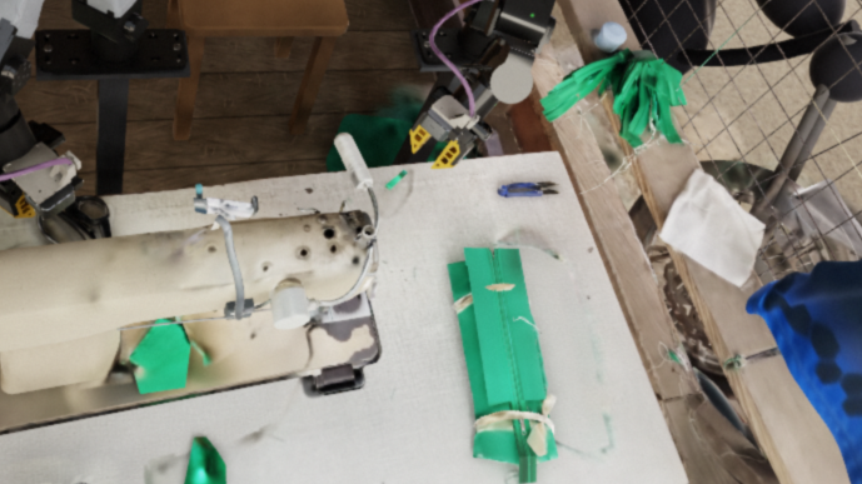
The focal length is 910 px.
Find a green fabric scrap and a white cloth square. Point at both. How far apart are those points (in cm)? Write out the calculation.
Green fabric scrap: at (164, 349), depth ≈ 112.4 cm
White cloth square: at (708, 242), depth ≈ 142.2 cm
Gap in the image plane ≈ 76.3 cm
Depth gap = 142.2 - 112.4 = 29.8 cm
Distance = √(gap in the image plane² + depth gap²) = √(76.3² + 29.8²) = 81.9 cm
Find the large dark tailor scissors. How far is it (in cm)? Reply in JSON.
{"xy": [71, 220], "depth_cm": 116.8}
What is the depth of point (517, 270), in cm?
131.7
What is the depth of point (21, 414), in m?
1.044
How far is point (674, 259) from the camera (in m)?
1.425
